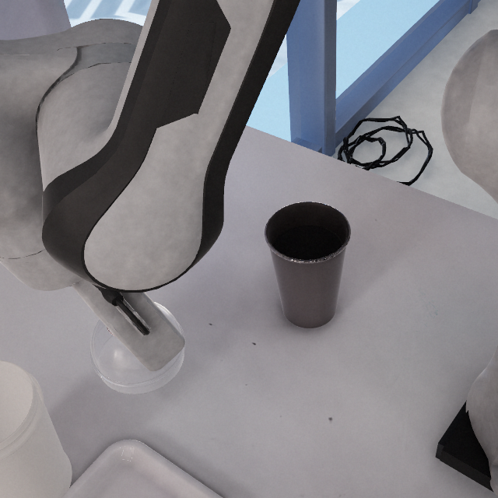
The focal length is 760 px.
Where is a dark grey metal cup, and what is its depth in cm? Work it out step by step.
Location: (294, 244)
Opposite edges: (300, 202), (329, 321)
Span in pixels = √((329 − 300)² + (321 − 202)²) = 122 px
Physical span ≈ 13.9 cm
Depth = focal length × physical span ÷ span in pixels = 760 × 13.9 ÷ 122 = 86.6 cm
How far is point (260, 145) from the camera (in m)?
1.09
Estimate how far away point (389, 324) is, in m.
0.85
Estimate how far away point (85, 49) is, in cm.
44.9
